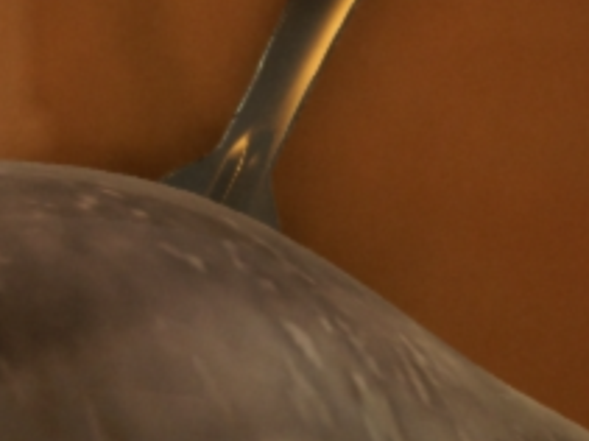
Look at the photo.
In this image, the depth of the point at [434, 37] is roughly 0.25m.
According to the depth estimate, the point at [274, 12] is 0.24m from the camera.
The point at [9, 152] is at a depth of 0.25m.
